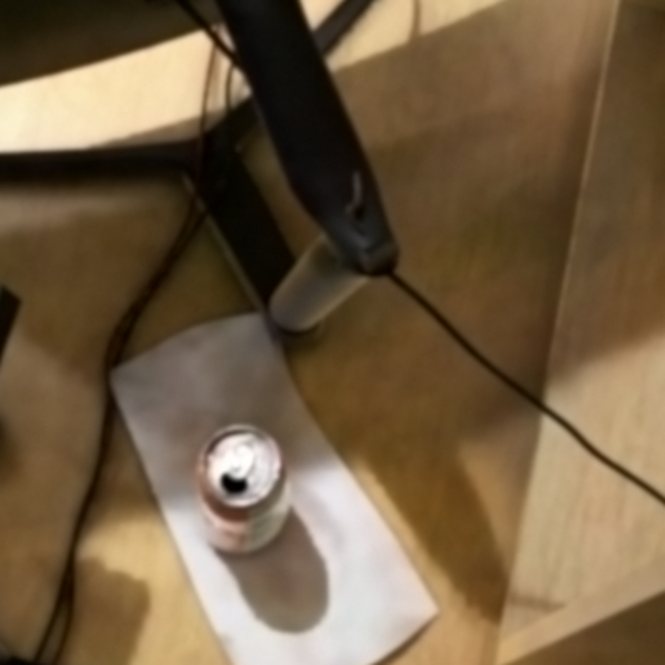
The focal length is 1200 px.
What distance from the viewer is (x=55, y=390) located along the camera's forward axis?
92.2 centimetres

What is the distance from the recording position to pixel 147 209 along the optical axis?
98.3cm

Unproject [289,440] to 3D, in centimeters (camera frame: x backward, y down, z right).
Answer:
(-91.8, 8.3, -3.4)

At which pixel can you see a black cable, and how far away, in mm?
[420,302], 693 mm

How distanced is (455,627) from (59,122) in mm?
525

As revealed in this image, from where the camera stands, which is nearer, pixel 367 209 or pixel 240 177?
pixel 367 209

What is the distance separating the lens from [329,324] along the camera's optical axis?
0.957 m

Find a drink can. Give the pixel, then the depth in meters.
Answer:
(244,462), 0.792 meters

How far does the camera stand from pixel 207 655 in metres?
0.858

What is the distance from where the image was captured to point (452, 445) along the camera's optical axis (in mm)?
927

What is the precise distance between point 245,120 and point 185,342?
200 mm

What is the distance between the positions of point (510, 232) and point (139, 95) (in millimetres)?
336

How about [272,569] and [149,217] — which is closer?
[272,569]

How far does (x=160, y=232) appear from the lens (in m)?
0.976

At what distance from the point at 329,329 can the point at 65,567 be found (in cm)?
27.5

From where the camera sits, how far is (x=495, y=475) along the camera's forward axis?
92.1 cm

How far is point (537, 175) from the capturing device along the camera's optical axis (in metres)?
1.016

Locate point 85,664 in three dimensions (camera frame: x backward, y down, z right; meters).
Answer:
(-0.850, 0.239, -0.178)

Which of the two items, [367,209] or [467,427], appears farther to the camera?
[467,427]
